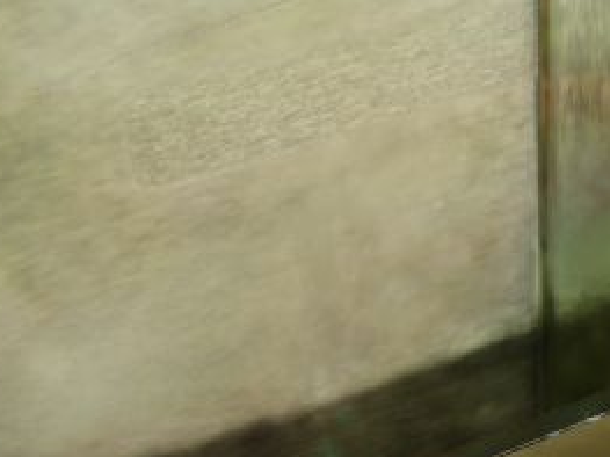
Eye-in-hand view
Operator: how far away is point (448, 182) from the camera in this shot
Robot: 461 millimetres.
Operator: Give the depth of point (195, 393) relative to the camera.
Robot: 457 millimetres.
Operator: Depth check: is point (469, 249) in front of point (107, 279) from the camera's point of view?
Robot: Nope.
Operator: Find the real distance, not the image one, between point (302, 207) and point (107, 279).
Robot: 73 millimetres.
